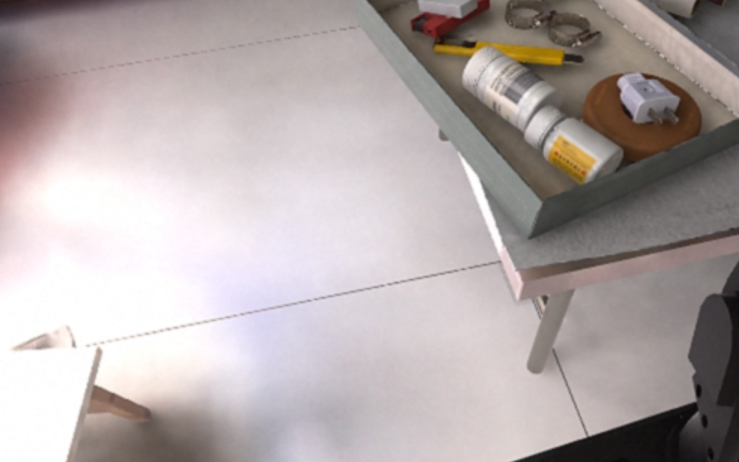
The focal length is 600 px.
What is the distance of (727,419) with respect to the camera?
8.52 inches

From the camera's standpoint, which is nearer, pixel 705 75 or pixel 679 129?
pixel 679 129

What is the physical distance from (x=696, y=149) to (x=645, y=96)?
53mm

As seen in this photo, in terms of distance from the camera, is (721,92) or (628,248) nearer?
(628,248)

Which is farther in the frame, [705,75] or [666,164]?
[705,75]

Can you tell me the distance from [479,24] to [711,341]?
403 mm

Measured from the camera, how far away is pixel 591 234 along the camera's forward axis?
411 mm

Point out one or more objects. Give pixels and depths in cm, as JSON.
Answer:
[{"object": "steel hose clamp", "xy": [539, 6], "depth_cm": 55.2}, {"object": "white bottle", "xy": [588, 152], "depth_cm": 40.4}]

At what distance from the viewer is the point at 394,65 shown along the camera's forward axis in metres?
0.525

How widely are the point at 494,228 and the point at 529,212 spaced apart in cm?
4.5

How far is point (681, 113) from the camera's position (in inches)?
17.47

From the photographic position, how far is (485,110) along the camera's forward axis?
481 mm

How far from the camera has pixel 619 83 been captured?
45.5cm

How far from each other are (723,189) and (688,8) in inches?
7.80

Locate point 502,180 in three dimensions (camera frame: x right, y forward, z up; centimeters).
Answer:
(9.4, 41.4, 3.5)

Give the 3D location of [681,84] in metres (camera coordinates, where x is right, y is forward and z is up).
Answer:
(0.261, 0.487, 0.122)

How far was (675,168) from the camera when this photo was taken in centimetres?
43.0

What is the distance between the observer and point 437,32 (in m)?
0.525
